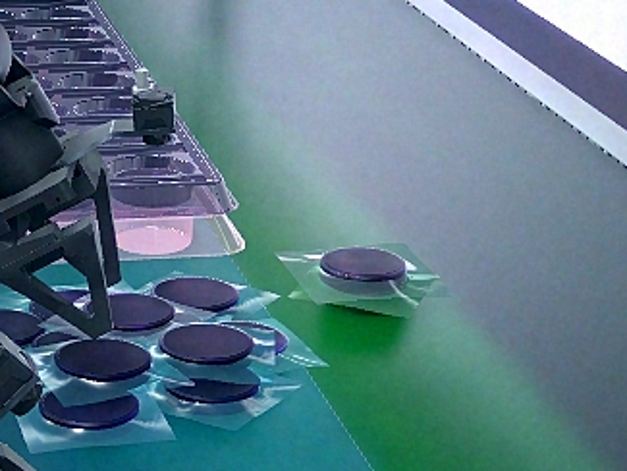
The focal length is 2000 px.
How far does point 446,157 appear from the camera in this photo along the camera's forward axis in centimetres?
178.0

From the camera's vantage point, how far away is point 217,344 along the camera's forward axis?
4.258ft

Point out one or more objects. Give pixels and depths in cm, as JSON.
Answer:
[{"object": "shallow black disc", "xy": [101, 365], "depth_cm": 125.6}]

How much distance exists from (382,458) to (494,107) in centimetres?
78.6

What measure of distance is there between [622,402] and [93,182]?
14.66 inches

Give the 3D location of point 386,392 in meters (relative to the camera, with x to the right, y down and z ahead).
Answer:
(0.048, 0.102, 1.299)

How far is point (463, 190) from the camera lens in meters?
1.697

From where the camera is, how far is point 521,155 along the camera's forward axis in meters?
1.797

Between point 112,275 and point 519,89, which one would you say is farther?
point 519,89

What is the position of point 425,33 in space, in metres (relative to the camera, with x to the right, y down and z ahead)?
(0.122, -0.221, 2.195)

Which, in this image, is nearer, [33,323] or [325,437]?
[325,437]

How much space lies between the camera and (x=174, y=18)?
7.231 ft

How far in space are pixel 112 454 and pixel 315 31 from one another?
1056 mm

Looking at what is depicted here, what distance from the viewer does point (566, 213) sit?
165.4cm

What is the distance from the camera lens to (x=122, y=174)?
153.3 cm

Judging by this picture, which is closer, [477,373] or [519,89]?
[477,373]

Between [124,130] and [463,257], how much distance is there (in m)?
0.409

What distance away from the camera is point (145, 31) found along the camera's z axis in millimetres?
2142
